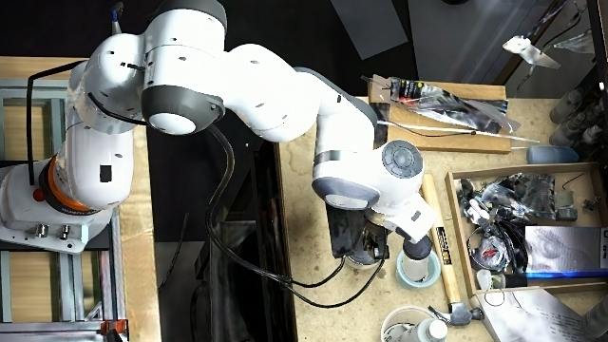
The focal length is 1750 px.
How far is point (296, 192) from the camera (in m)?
3.194
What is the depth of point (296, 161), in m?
3.218
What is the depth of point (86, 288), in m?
3.156
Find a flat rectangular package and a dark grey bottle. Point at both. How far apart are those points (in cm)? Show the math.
Flat rectangular package: pixel (571, 252), depth ≈ 321.5 cm
Dark grey bottle: pixel (560, 109), depth ≈ 332.6 cm
Gap in the image plane ≈ 26.6 cm
Depth gap = 332.6 - 321.5 = 11.1 cm
Straight-line distance = √(gap in the image plane² + depth gap²) = √(26.6² + 11.1²) = 28.8 cm
